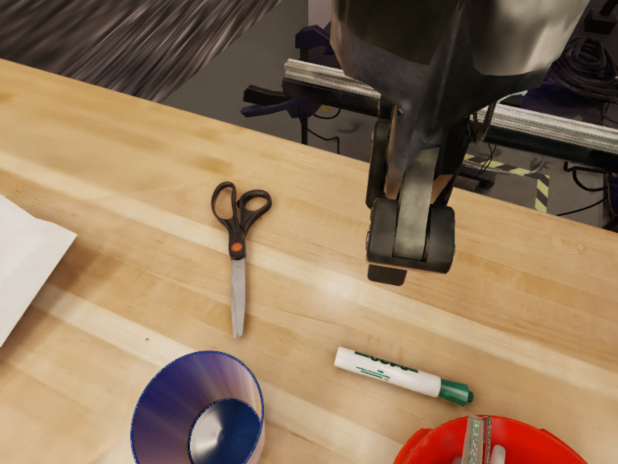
What's the camera depth reading for the clear writing utensil at <478, 433>, in centimetres?
Answer:
23.2 centimeters.
From the viewpoint of this shot, is the black scissors at <234, 233> under 30 centimeters away? Yes or no?
Answer:
No.
Checking: how far is pixel <462, 432> from my camera right now, in centimetres?
Answer:
26.8 centimeters.
what is distance of the white marker at <381, 370> to the camera
In centimetres, please.
Answer:
32.3 centimeters.
What's the camera's distance to pixel <353, 18>, in centimetres?
Answer:
10.8 centimeters.
Would you say pixel <304, 325> is behind pixel <512, 134>, depth-wise, from the camera's view? Yes or no?
Answer:
No.
